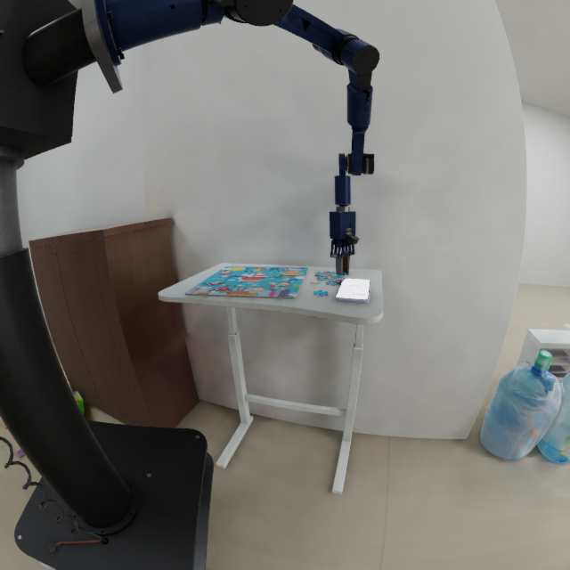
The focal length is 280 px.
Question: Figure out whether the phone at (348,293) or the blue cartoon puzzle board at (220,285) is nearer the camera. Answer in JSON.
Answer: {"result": "phone"}

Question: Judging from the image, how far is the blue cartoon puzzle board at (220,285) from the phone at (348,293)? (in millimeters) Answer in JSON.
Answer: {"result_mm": 356}

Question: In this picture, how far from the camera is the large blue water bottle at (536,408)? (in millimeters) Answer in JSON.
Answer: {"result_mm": 671}

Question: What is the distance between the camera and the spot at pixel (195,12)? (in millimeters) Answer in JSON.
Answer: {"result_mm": 218}

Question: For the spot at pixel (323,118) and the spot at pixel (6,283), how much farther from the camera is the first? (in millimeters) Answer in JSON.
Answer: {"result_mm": 565}

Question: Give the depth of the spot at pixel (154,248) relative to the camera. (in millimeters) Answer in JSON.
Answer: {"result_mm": 1032}

